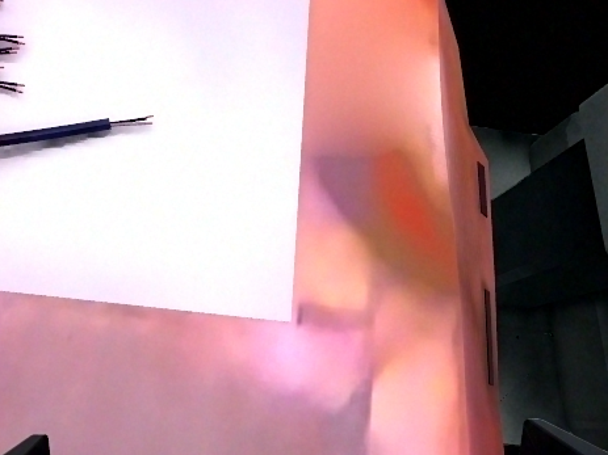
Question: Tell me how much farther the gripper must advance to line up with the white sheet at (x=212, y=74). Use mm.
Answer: 240 millimetres

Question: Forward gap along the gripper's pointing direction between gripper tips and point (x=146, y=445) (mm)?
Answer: 118 millimetres

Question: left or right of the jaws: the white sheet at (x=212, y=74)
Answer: left

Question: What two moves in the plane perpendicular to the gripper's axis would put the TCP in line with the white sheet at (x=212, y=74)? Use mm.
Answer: left: 26 millimetres; up: 53 millimetres

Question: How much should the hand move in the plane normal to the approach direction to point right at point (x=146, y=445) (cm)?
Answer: left: 5.2 centimetres; down: 10.6 centimetres

